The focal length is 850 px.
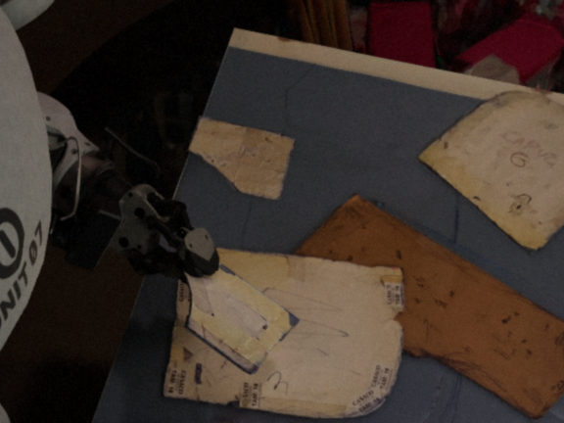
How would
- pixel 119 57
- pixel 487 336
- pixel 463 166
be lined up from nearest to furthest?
1. pixel 487 336
2. pixel 463 166
3. pixel 119 57

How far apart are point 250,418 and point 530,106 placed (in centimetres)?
69.8

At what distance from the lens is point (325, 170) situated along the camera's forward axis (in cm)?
116.2

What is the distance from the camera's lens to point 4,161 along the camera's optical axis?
1.420 ft

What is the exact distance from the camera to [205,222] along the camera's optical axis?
107.4 cm

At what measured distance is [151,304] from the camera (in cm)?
98.1

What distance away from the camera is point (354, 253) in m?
1.063

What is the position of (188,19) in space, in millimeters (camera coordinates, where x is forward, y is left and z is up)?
(2137, 235, 483)

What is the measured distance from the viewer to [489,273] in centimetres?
106.5

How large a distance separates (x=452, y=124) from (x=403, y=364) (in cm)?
43.9

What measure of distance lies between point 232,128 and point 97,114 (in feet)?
2.856

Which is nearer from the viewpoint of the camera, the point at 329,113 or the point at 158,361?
the point at 158,361

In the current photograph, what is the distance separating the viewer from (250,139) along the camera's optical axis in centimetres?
118.5

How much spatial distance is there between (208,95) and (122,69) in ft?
0.786

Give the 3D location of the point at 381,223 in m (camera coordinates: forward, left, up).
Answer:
(1.102, -0.129, -0.016)

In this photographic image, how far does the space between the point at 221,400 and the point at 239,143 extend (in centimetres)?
40.4

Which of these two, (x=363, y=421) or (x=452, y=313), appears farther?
(x=452, y=313)

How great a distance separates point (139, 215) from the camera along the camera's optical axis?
0.893 metres

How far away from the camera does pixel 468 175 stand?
46.61 inches

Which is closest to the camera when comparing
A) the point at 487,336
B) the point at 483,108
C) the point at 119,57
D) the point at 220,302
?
the point at 220,302

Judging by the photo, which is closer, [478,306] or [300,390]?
[300,390]

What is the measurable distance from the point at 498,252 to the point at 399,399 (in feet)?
0.894

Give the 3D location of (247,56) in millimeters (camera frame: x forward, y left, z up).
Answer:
(1314, 54, 240)
